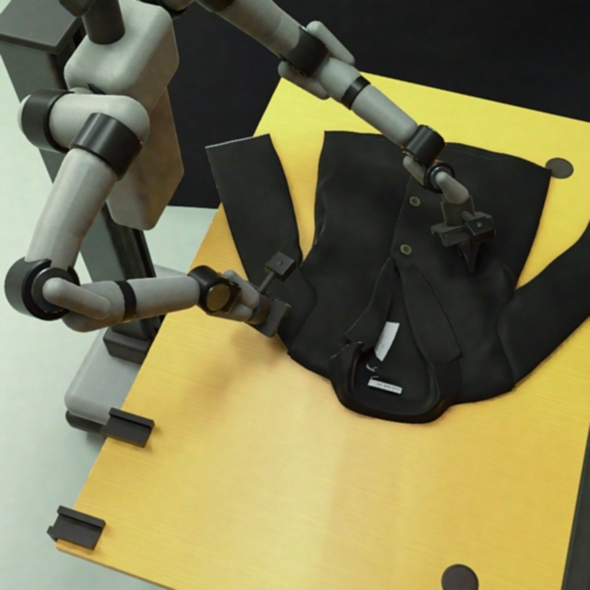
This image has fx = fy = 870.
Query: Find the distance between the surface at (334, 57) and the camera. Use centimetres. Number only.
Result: 159
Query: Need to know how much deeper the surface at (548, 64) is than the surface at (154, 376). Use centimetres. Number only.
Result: 65
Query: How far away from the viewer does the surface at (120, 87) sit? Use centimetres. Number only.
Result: 133
